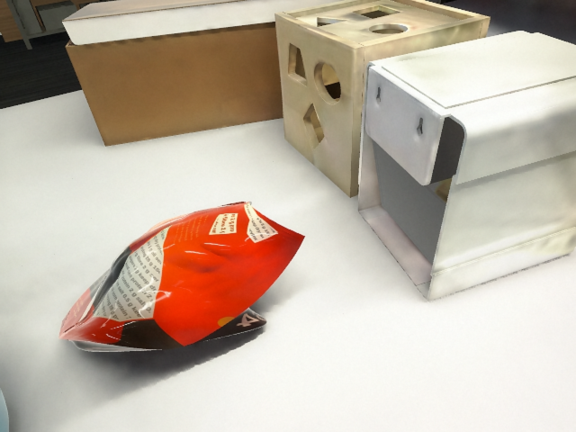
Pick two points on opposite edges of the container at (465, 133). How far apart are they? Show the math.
True size ≈ 17.3 cm
Edges: (467, 41), (467, 287)
Size in pixels = 287 − 41 = 246 px
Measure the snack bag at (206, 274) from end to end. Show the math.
True size ≈ 16.1 cm
Edges: (72, 307), (296, 253)
Size in pixels = √((296 − 72)² + (307 − 253)²) = 230 px
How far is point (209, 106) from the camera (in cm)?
51.1
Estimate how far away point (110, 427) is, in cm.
24.1
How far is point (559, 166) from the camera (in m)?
0.253
